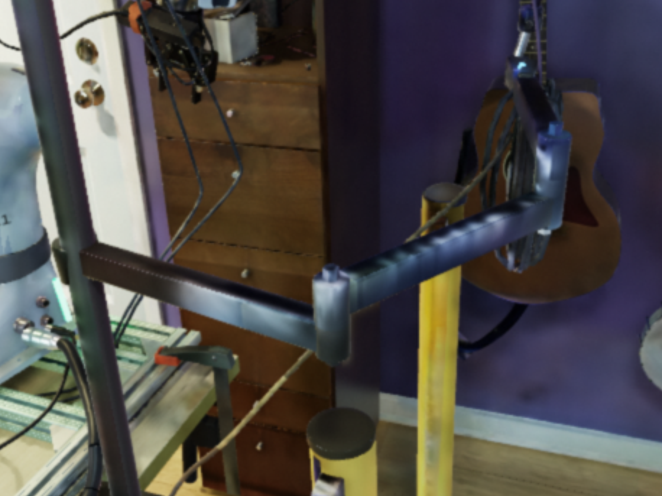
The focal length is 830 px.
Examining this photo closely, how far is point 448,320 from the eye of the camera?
130.8cm

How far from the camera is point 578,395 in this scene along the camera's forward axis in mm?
2127

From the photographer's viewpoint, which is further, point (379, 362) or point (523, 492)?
point (379, 362)

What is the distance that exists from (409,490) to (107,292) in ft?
3.53

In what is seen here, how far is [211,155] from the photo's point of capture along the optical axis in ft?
5.34

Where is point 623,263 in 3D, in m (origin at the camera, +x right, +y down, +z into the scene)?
(0.670, 0.037, 1.926)

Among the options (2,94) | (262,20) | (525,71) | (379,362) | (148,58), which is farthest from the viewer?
(379,362)

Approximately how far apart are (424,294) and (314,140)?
1.336 feet

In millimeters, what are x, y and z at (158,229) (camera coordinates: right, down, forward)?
(-485, -53, 2296)

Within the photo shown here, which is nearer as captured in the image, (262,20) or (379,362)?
(262,20)

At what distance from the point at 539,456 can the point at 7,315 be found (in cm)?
155.6

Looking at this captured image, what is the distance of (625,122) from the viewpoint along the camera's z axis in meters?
1.78

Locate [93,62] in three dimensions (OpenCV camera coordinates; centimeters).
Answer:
(-61.0, -47.5, 209.5)

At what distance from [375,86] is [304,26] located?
208mm

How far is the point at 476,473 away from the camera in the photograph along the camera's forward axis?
2.15 meters

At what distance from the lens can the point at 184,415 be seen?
106.8 cm

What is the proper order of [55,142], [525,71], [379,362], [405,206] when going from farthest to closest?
[379,362], [405,206], [525,71], [55,142]

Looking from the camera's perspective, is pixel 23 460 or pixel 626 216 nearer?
pixel 23 460

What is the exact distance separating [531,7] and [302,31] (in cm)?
99.7

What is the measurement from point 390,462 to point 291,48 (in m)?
1.12

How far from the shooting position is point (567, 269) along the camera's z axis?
176.7 cm

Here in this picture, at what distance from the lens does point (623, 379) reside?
2066 millimetres

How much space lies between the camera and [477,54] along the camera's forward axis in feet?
5.92
